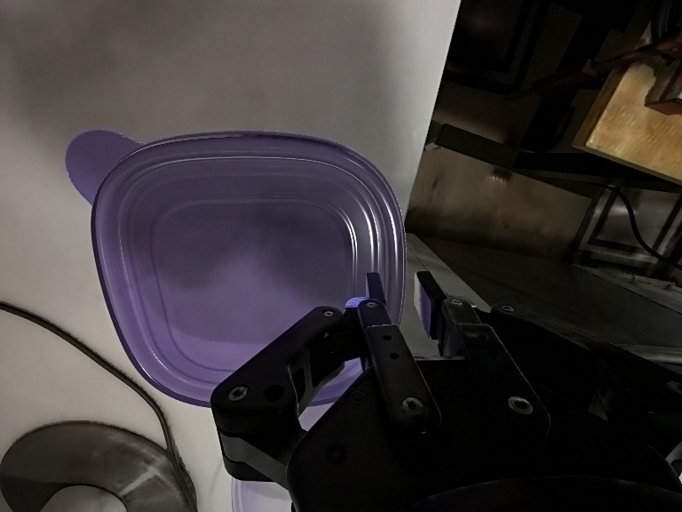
From where the picture was taken, the surface at (592, 174) is about 659 mm away.
Of the black power cord seen at (639, 238) and the surface at (445, 111), the one farther from the camera is the surface at (445, 111).
In this image, the depth of the surface at (434, 191) is roughly 1117 mm.
The z-distance from the camera to the surface at (398, 410) is 67 mm.
